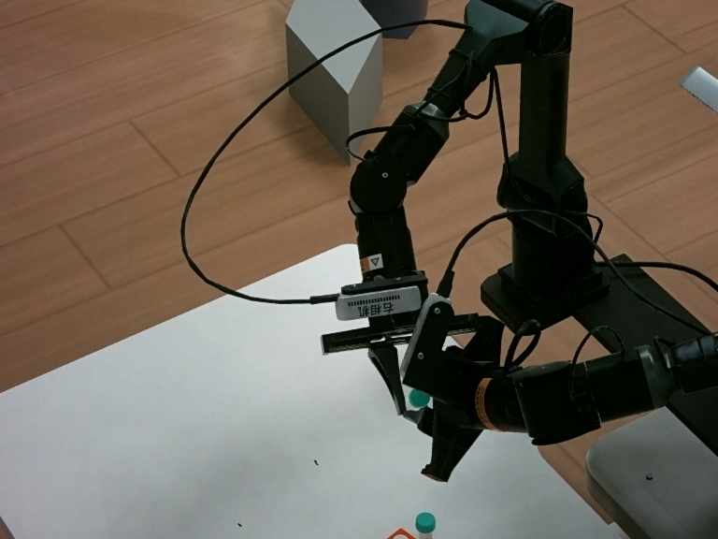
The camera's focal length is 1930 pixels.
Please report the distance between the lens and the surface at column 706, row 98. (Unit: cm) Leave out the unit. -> 190
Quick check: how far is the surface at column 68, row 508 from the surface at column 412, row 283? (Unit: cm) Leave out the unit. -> 54
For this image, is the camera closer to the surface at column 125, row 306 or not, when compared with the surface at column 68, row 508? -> No.
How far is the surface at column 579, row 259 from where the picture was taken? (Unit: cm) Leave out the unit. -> 234
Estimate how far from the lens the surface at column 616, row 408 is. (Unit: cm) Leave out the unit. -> 169
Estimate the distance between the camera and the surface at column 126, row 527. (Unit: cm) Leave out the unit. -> 217
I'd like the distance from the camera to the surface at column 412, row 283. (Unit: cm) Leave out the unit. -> 192
